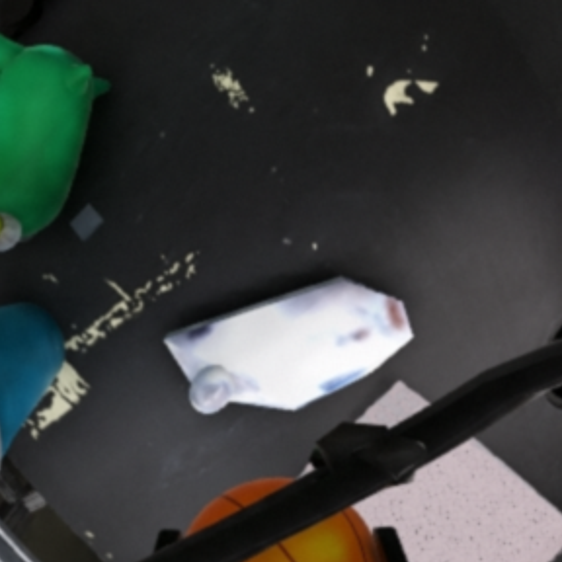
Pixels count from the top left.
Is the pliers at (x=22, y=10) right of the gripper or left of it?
left
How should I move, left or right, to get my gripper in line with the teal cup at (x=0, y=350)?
left
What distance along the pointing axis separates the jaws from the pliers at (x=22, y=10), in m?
0.142m
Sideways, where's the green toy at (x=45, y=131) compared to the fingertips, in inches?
left: 4.7in
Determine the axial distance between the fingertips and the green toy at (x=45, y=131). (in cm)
10.4cm
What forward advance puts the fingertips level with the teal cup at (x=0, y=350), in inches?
3.1in
